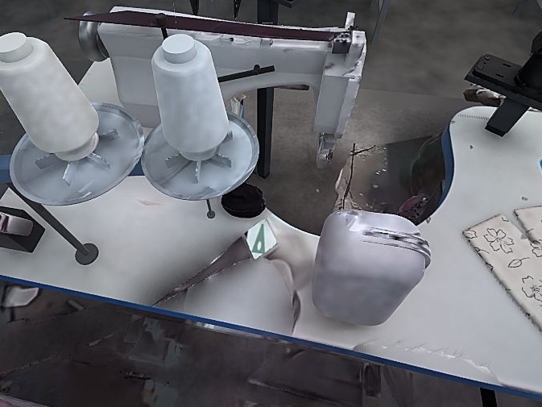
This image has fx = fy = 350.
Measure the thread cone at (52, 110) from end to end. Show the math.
Actual size ≈ 12.7 cm
Endpoints: (0, 37), (85, 156)
Size in the image = sqrt((85 - 0)^2 + (156 - 37)^2) = 146 px
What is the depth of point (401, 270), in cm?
35.7
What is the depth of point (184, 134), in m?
0.321
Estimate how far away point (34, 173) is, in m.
0.375
